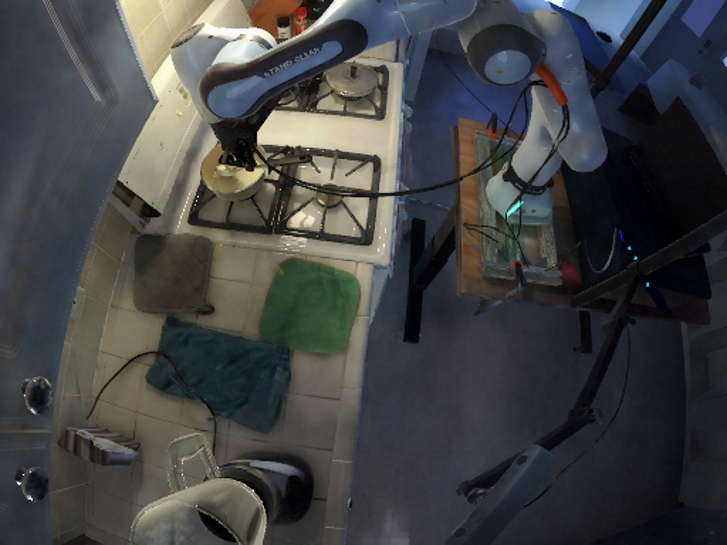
**Estimate the camera's range to the blue towel at (x=223, y=378). Answer in centimeters.**
65.4

**What is the distance between the camera and the blender at (x=291, y=480) in centimeters?**
53.6

**What's the depth to the green cloth at (x=308, y=293) in centimeters?**
73.6

**What's the z-distance of the burner grate at (x=376, y=115) from the camera in centimeters?**
93.5

**whether the striped block at (x=101, y=440) is farther from the viewer than the grey quilted pot holder at (x=179, y=268)
Answer yes or no.**
no

